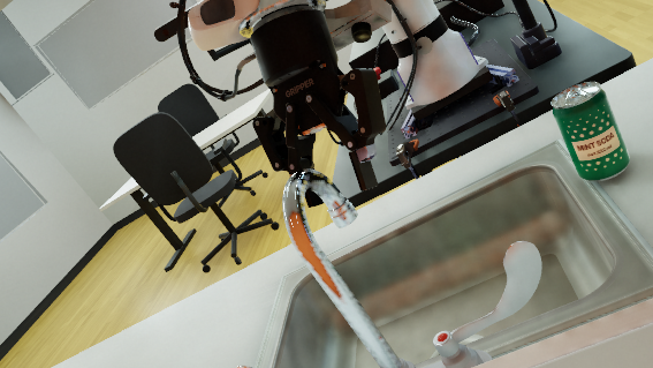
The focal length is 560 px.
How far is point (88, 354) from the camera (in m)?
1.181
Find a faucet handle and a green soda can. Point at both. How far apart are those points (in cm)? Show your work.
Faucet handle: at (529, 268), depth ≈ 45.5 cm
Green soda can: at (592, 132), depth ≈ 61.7 cm
Difference across the image ≈ 18.4 cm
Depth difference = 61.7 − 45.5 = 16.2 cm
Straight-line distance = √(difference across the image² + depth difference²) = √(18.4² + 16.2²) = 24.5 cm
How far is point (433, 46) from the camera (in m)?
1.096
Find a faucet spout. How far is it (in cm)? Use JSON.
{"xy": [295, 212], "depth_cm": 43.9}
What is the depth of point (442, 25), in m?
1.102
